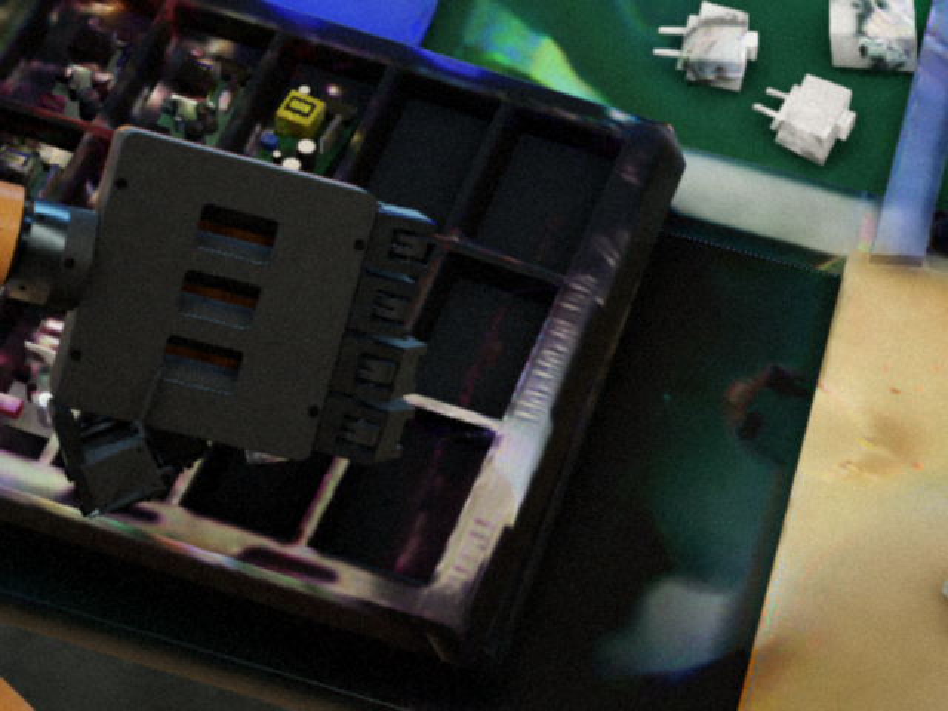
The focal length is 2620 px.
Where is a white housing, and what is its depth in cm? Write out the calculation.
Pixel: (701, 55)
Edges: (698, 82), (716, 4)
Apparent size = √((716 − 698)² + (82 − 4)²) = 80 px
Real size ≈ 5.0 cm
Depth = focal length × real size / apparent size = 2620 × 5.0 / 80 = 163.8 cm
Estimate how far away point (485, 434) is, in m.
1.35
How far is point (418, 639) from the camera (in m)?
1.29
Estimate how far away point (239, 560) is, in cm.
128.9
